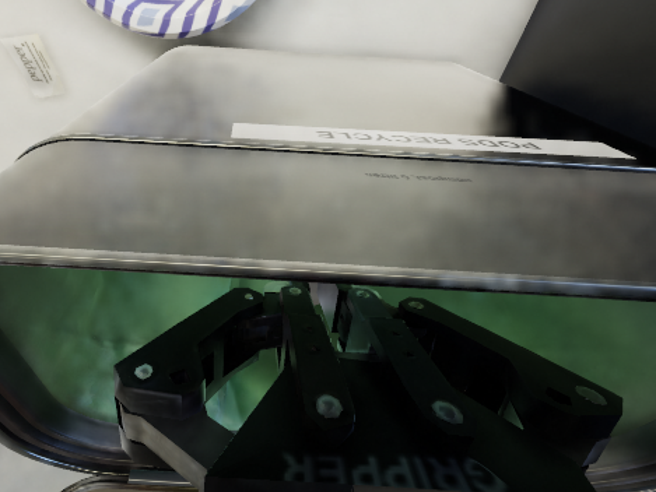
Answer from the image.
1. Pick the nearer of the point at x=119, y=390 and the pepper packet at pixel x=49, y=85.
point at x=119, y=390
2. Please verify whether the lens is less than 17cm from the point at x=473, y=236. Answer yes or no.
yes
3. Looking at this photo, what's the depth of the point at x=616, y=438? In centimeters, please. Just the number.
15.8
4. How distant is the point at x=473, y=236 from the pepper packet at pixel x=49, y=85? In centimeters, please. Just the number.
28.2
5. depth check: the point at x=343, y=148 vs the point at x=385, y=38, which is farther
point at x=385, y=38
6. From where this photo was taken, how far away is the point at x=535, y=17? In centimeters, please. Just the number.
23.3
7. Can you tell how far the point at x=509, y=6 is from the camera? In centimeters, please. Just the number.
23.0
